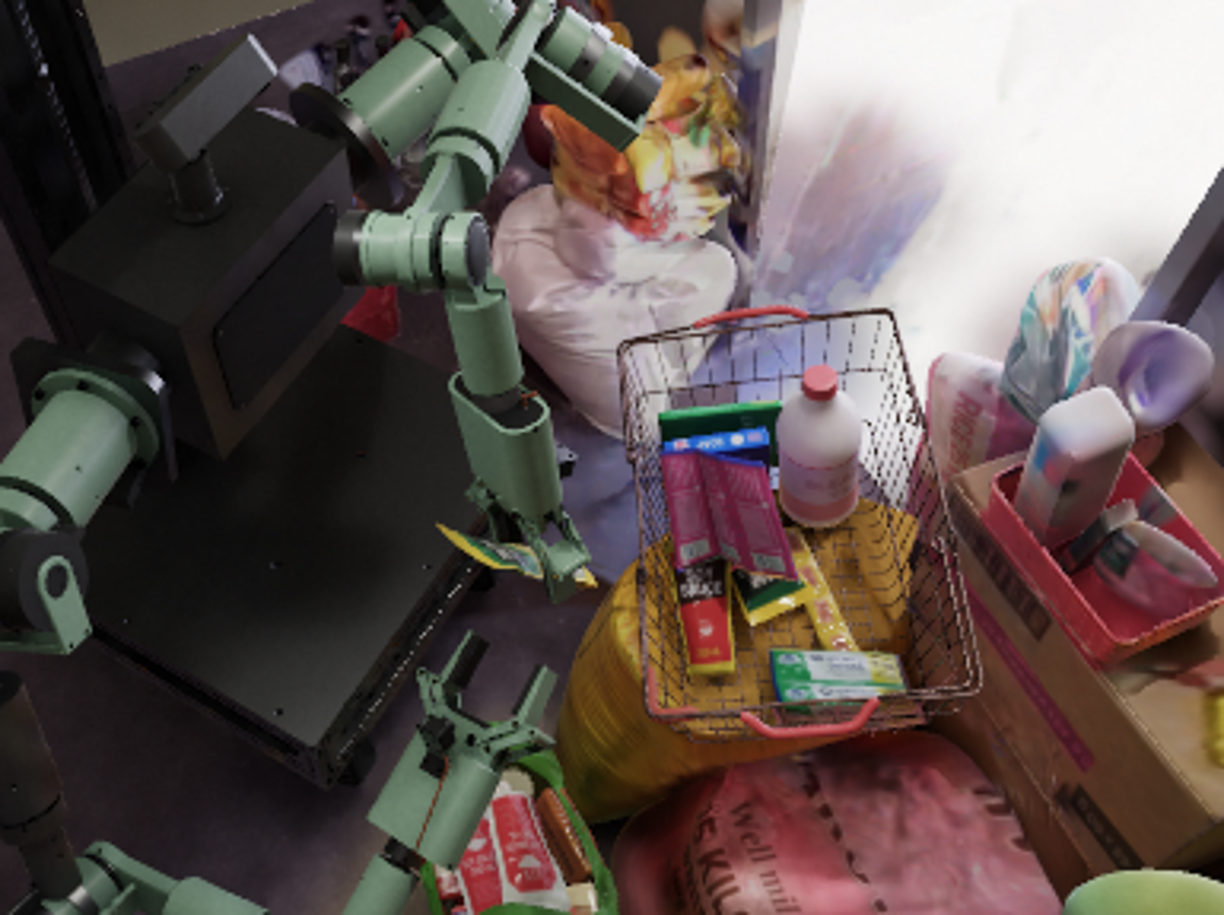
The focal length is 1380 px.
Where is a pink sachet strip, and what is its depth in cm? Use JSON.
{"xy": [710, 513], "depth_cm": 152.5}
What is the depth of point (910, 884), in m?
1.44
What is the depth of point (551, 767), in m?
1.65
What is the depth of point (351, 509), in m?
1.74
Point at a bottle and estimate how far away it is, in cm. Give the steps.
Location: (828, 484)
Endpoints: (779, 459), (861, 459)
Size in pixels = 861 - 779 = 82 px
Actual size ≈ 8.7 cm
Depth = focal length × actual size / size in pixels = 1380 × 8.7 / 82 = 146.4 cm
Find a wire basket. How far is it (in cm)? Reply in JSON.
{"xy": [640, 579], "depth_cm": 138.9}
